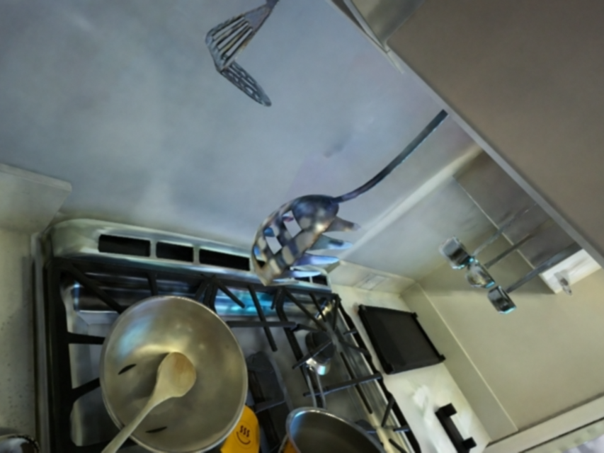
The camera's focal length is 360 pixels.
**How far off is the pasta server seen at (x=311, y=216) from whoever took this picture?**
about 0.249 meters

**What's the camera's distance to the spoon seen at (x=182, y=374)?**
about 0.495 meters

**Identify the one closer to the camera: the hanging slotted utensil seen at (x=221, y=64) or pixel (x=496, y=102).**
pixel (x=496, y=102)

